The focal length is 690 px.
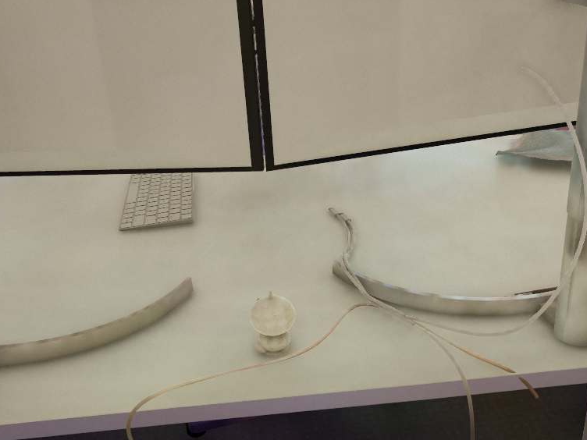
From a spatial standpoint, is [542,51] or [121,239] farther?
[121,239]

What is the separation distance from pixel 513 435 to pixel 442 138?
1.414 metres

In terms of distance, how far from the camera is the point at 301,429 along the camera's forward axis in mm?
1968

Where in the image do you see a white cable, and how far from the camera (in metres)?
[332, 210], 1.062 metres

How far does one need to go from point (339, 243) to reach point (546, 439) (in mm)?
1236

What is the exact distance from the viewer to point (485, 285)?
0.845 meters

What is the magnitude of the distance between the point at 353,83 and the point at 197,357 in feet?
1.094

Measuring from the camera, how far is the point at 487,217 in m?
1.022

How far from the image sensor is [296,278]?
2.908ft

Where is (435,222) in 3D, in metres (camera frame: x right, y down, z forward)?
(0.209, 0.004, 1.016)

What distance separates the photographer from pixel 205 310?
82.8 centimetres

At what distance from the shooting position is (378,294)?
0.827m

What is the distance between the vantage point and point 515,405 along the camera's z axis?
2009 mm

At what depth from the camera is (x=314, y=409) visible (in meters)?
0.683

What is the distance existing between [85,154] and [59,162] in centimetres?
4.0

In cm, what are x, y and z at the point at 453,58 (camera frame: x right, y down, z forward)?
(15.6, -15.8, 67.3)

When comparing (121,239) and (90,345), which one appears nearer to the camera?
(90,345)

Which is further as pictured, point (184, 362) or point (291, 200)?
point (291, 200)
